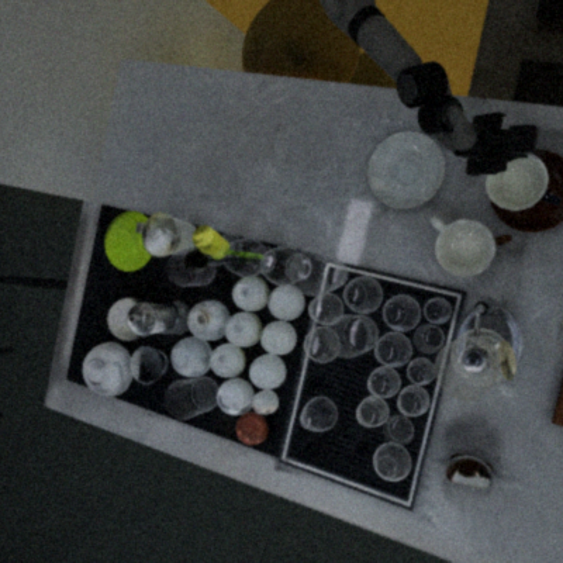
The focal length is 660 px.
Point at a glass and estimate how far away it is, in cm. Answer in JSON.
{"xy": [389, 459], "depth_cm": 129.3}
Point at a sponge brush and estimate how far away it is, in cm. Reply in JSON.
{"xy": [213, 238], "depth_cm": 126.1}
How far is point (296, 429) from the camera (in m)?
1.430
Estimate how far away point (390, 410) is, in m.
1.351
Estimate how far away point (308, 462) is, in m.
1.417
